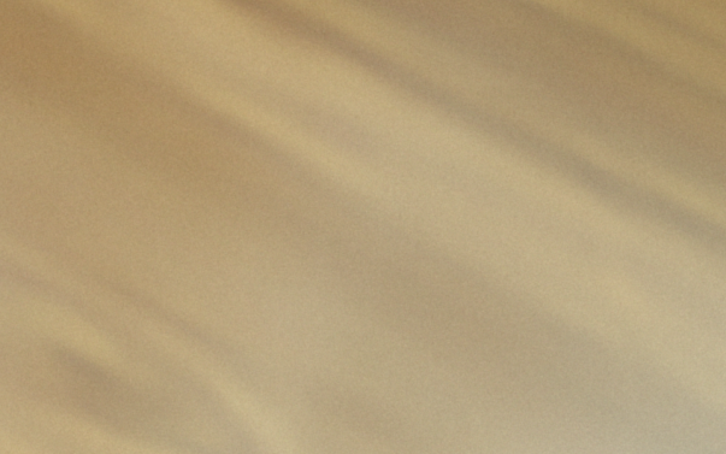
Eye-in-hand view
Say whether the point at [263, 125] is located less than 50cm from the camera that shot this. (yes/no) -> yes
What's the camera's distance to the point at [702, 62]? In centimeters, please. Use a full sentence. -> The estimated depth of the point at [702, 62] from the camera is 25cm.
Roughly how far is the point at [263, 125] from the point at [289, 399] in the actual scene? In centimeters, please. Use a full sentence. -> As the crow flies, the point at [263, 125] to the point at [289, 399] is 5cm.
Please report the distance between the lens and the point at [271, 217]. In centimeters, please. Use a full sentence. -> The distance from the camera to the point at [271, 217] is 24cm.
